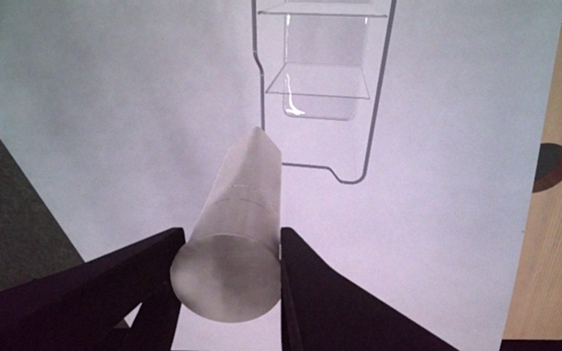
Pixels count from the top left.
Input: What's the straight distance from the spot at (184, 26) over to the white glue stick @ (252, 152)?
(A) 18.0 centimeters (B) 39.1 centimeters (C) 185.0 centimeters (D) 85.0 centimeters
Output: A
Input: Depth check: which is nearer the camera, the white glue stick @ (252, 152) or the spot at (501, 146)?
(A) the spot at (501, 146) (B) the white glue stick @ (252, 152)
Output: B
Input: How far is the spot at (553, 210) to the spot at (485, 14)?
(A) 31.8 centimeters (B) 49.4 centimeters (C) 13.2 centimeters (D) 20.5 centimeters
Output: D
